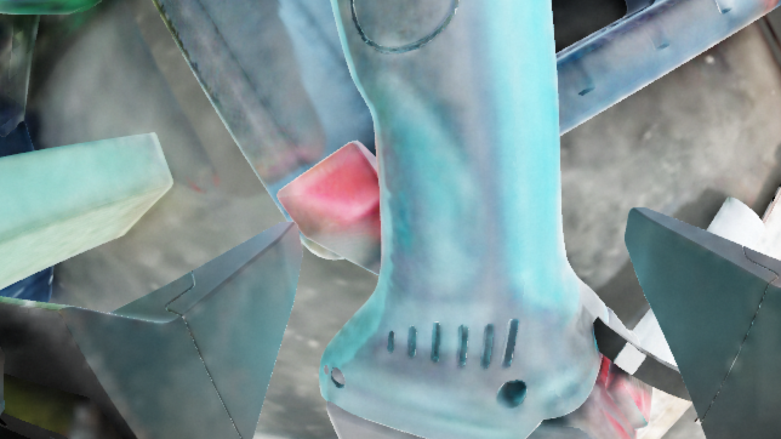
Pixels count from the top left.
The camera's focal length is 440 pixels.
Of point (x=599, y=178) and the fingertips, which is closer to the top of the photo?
point (x=599, y=178)
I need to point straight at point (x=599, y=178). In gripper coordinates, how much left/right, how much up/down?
right by 8.6 centimeters, down by 3.1 centimeters
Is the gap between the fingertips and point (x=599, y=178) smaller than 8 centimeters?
no
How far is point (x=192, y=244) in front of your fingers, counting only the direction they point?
13.4 centimeters
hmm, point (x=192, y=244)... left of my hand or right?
left
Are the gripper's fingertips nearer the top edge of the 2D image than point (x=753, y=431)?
yes
